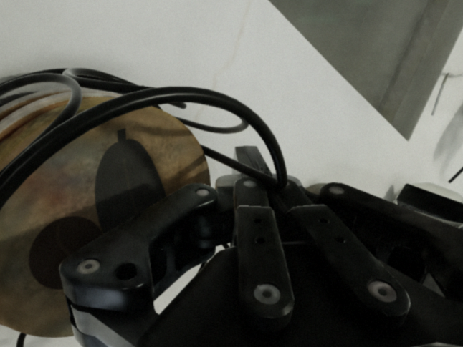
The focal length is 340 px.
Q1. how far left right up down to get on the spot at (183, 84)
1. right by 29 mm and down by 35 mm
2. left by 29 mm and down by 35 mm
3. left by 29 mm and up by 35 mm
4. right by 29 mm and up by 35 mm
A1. 3.

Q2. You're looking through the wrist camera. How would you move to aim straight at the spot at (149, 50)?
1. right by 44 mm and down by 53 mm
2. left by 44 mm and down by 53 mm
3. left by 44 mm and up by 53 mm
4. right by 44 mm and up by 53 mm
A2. 3.

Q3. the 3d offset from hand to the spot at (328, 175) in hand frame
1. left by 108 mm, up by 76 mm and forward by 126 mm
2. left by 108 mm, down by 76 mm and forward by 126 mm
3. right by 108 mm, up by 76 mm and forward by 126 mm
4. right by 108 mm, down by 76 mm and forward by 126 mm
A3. 4.

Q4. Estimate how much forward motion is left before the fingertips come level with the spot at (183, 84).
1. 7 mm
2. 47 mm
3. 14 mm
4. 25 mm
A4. 4.

